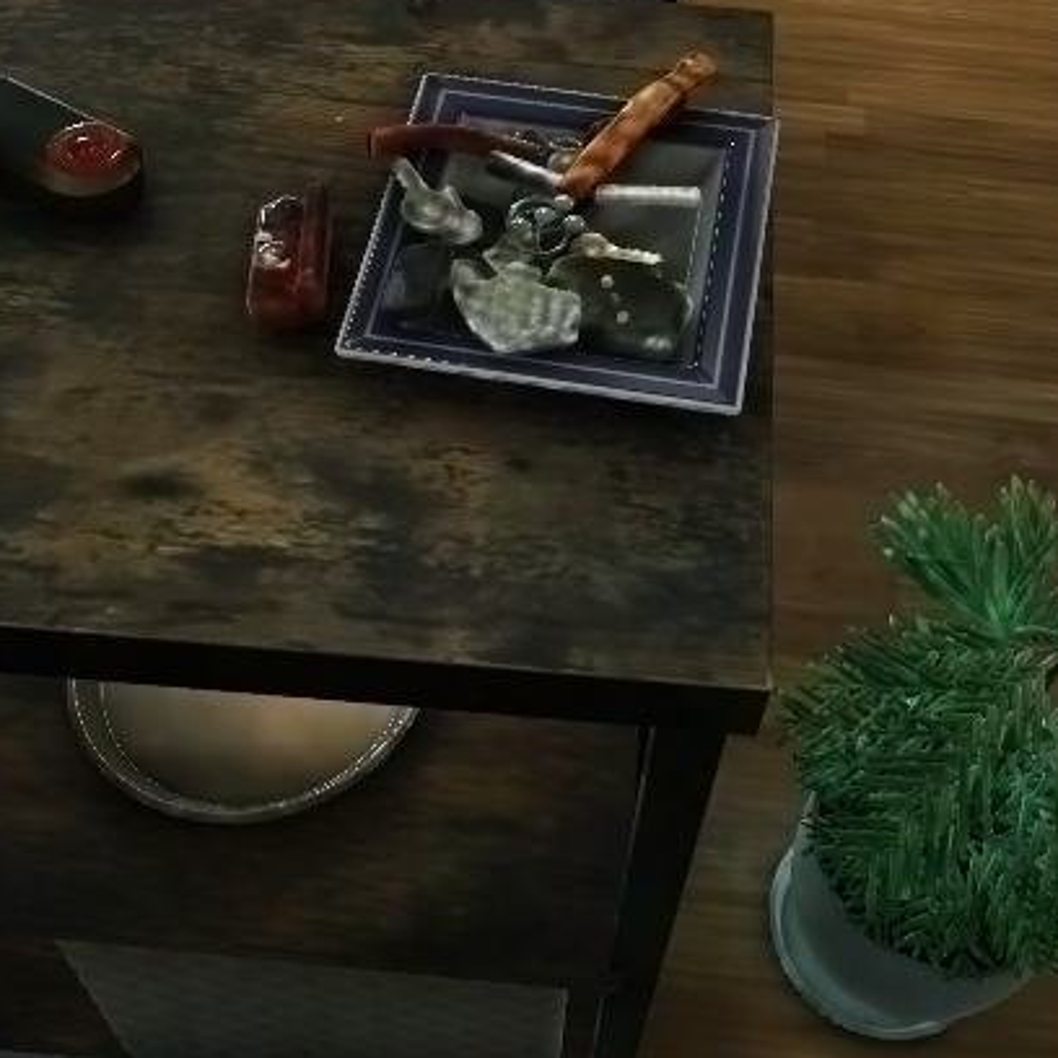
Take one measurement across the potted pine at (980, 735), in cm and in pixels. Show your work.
Actual span: about 28.8 cm
Opposite edges: (922, 508), (1042, 972)
Span in the image = sqrt((1042 - 922)^2 + (972 - 508)^2) = 479 px
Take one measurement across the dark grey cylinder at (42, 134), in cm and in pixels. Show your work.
Actual span: about 3.9 cm
Opposite edges: (15, 192), (59, 101)
Span in the image = sqrt((59 - 15)^2 + (192 - 101)^2) = 101 px
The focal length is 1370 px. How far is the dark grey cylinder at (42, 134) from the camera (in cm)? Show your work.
Depth = focal length * actual span / span in the image = 1370 * 3.9 / 101 = 52.9 cm
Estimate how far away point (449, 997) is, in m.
0.81
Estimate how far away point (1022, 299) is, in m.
1.60
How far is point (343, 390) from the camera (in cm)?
47.8
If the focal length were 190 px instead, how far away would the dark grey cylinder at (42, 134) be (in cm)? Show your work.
Depth = focal length * actual span / span in the image = 190 * 3.9 / 101 = 7.3 cm
